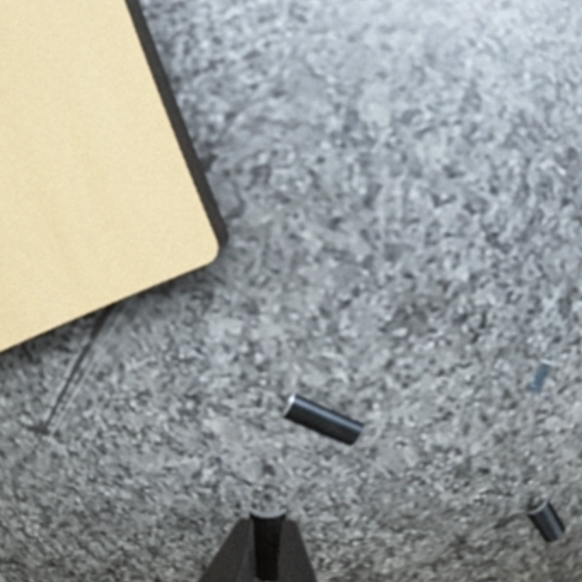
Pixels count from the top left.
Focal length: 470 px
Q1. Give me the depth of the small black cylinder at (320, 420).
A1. 136mm.

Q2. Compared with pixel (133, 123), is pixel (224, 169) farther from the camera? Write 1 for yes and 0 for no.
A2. 1

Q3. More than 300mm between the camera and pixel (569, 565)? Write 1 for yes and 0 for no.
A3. 0

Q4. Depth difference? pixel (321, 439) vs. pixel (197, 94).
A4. 24mm.

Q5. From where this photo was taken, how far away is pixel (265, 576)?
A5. 103mm.

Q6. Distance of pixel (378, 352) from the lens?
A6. 134mm.

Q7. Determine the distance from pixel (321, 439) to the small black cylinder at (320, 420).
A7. 9mm.

